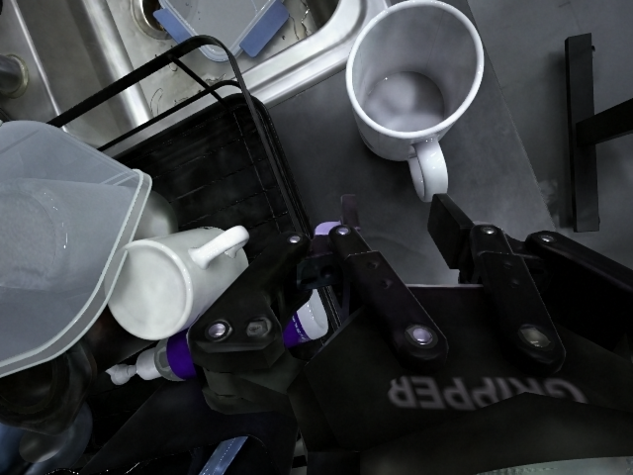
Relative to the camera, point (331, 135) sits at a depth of three hundred twenty-two millimetres.
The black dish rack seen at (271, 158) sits two hundred ten millimetres from the camera.
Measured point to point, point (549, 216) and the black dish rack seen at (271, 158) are two hundred fifty-seven millimetres apart.
